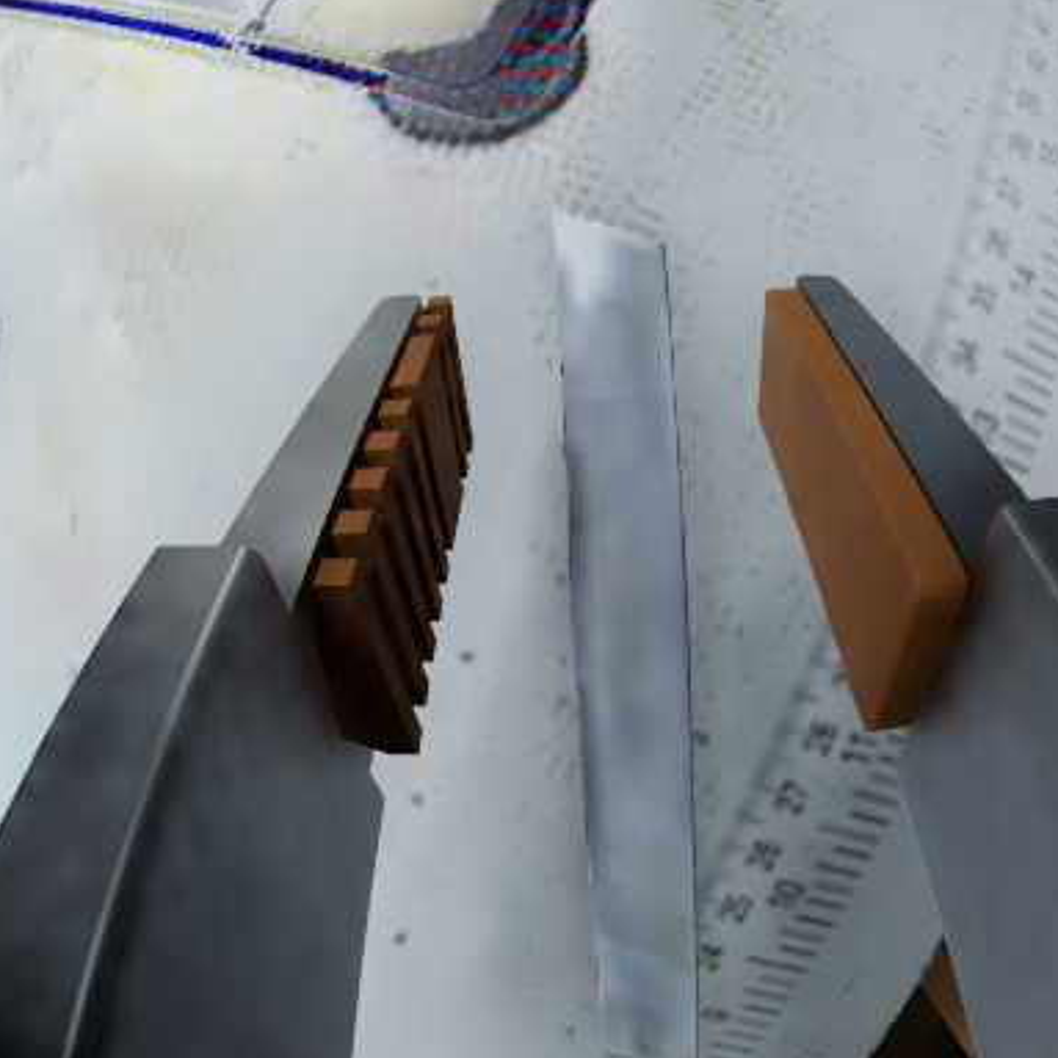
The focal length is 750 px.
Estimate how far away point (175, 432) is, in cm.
10.0
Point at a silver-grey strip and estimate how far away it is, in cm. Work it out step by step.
Location: (633, 683)
Edges: (574, 643), (687, 637)
Span in the image = √((687 − 574)² + (643 − 637)²) = 113 px
True span ≈ 1.5 cm
Distance from the camera = focal length × true span ÷ span in the image = 750 × 1.5 ÷ 113 = 10.0 cm
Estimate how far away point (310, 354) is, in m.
0.10
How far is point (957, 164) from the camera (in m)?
0.11
